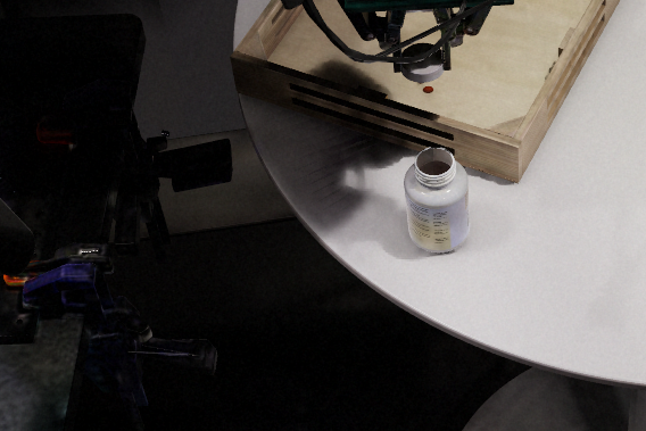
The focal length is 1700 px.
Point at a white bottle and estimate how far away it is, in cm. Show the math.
Location: (429, 200)
Edge pixels: (406, 200), (468, 198)
Size in pixels = √((468 - 406)² + (200 - 198)²) = 62 px
Physical size ≈ 5.4 cm
Distance from the camera = focal length · physical size / size in pixels = 1700 · 5.4 / 62 = 148.1 cm
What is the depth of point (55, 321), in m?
1.544
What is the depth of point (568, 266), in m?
1.495
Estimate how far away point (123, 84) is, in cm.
166.5
